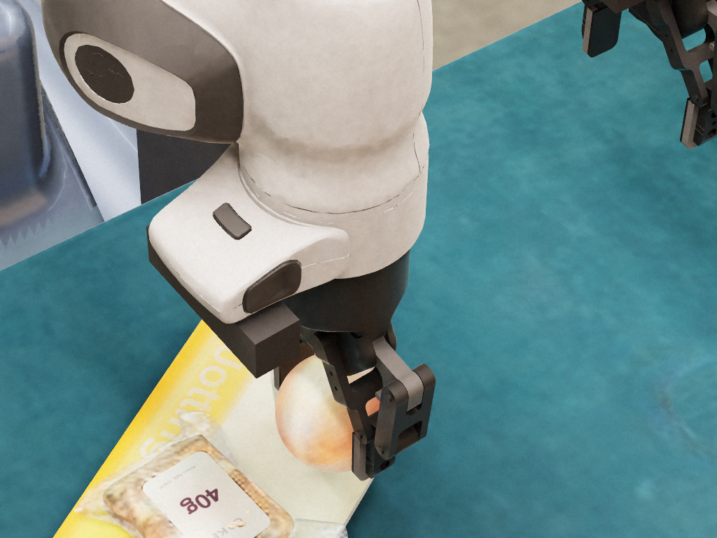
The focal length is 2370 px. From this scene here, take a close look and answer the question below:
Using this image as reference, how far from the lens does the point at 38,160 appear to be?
5.710 ft

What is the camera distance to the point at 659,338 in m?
1.498

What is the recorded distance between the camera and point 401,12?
39.45 inches

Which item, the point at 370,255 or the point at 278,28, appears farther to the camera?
the point at 370,255

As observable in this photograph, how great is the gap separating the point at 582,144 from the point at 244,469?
36.0 centimetres

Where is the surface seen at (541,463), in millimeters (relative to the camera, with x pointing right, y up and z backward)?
(111, -117, -1431)

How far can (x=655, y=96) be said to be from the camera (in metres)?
1.644

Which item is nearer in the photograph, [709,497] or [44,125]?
[709,497]

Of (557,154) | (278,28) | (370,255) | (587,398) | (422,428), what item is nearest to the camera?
(278,28)

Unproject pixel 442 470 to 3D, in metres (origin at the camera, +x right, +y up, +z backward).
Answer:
(0.050, -0.121, -1.425)

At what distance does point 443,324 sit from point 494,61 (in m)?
0.246

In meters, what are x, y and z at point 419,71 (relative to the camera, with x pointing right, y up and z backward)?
(0.027, 0.086, -1.034)

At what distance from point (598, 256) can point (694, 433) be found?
153mm

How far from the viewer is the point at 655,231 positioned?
5.116 ft

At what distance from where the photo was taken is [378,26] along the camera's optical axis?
99.7 cm

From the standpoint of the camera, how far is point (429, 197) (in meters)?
1.575

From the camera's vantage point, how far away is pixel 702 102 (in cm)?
133.7

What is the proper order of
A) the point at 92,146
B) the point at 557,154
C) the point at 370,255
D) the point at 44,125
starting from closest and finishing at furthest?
the point at 370,255, the point at 557,154, the point at 44,125, the point at 92,146

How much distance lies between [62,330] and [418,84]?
514 mm

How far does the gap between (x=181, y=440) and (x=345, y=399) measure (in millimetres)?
245

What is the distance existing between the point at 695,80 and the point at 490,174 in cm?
27.9

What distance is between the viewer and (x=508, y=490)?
141.7 cm

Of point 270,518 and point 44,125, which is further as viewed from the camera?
point 44,125
